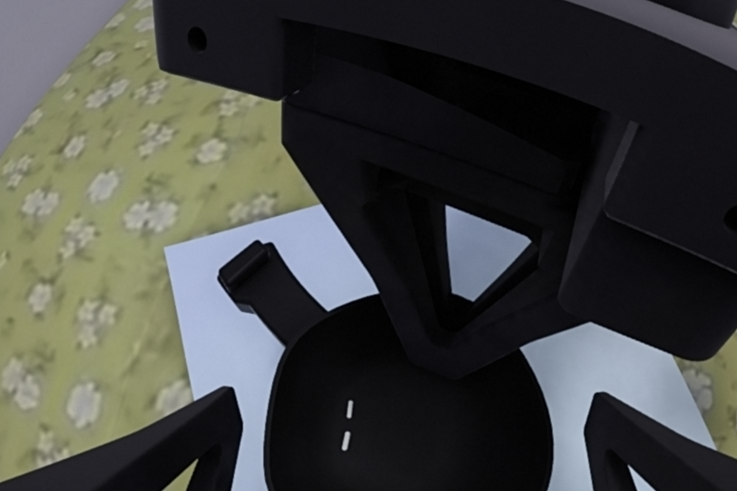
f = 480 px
how far ahead of the gripper tips is point <655, 355> along its axis -> roughly 0.074 m
After going 0.02 m forward, am I still short of point <261, 284>? -> yes
What side-to-side motion aligns the claw with point <655, 355>? -> right: 0.109 m
Estimate the left/right move needed to align the gripper with point <261, 284>. -> left: 0.044 m
Estimate the sideways and vertical offset of point <412, 248> from the gripper's line of sight. -> left: 0.000 m, then up: 0.041 m
